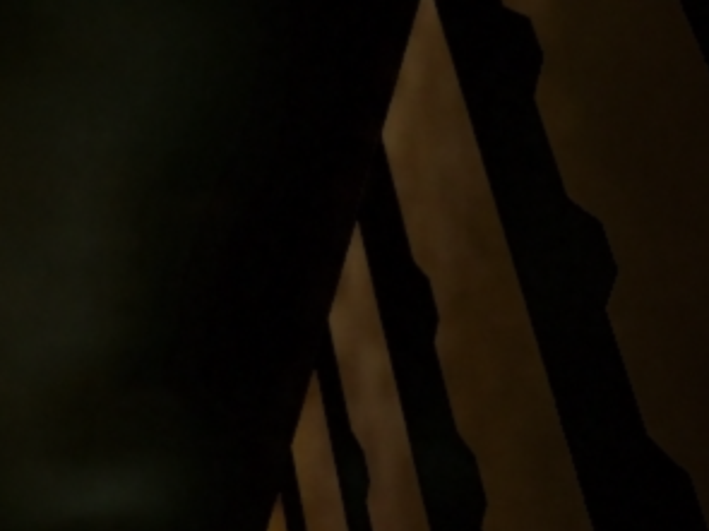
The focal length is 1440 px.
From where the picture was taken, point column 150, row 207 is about 47.6 centimetres away.
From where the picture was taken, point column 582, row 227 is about 30.9 centimetres away.
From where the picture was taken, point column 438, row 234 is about 40.6 centimetres away.
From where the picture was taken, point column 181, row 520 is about 69.7 centimetres away.
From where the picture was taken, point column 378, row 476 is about 49.0 centimetres away.
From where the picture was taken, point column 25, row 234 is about 47.4 centimetres away.
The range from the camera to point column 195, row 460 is 64.3 centimetres.
